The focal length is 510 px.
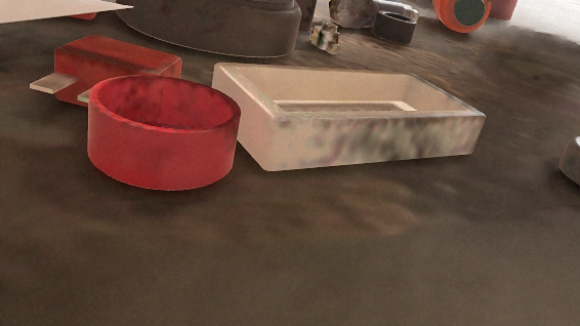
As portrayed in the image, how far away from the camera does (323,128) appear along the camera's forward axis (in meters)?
0.094

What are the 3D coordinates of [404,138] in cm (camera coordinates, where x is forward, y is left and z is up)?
(10.6, -2.4, 0.5)

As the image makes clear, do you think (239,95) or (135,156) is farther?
(239,95)

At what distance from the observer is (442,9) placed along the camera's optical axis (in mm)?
287

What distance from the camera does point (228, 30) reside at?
0.147 metres

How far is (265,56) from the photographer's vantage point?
15.6 centimetres

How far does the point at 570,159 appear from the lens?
0.118 metres

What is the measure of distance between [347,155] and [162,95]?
0.036 meters

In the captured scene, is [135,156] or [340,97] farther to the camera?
[340,97]

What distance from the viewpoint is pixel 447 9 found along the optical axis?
0.284 metres

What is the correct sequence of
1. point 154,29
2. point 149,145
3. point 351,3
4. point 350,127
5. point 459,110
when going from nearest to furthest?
point 149,145
point 350,127
point 459,110
point 154,29
point 351,3

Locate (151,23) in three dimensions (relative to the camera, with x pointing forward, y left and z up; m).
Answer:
(0.148, 0.038, 0.039)

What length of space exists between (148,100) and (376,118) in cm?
4.2

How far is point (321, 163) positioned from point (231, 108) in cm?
2.0

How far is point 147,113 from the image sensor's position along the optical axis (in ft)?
0.317

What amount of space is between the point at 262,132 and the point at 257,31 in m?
0.066

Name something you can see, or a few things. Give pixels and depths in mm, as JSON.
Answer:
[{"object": "red collar", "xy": [123, 132], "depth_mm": 77}, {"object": "dark grey hollow cylinder", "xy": [394, 28], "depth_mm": 215}]

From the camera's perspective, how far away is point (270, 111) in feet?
0.299
